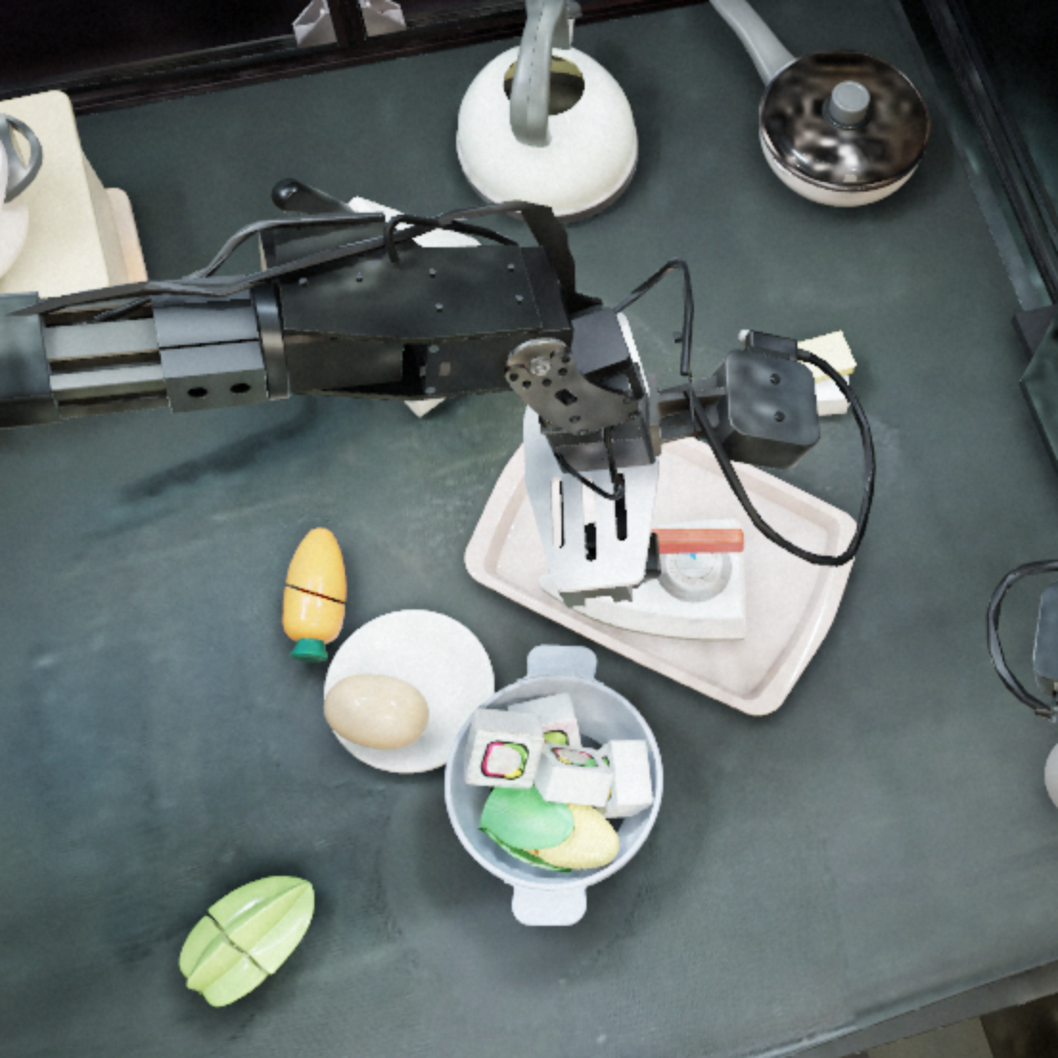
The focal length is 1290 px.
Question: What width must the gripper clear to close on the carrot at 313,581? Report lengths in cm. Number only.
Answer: 3.5

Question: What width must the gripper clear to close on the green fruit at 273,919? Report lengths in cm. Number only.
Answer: 5.0

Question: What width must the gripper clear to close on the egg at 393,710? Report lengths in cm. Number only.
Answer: 5.8

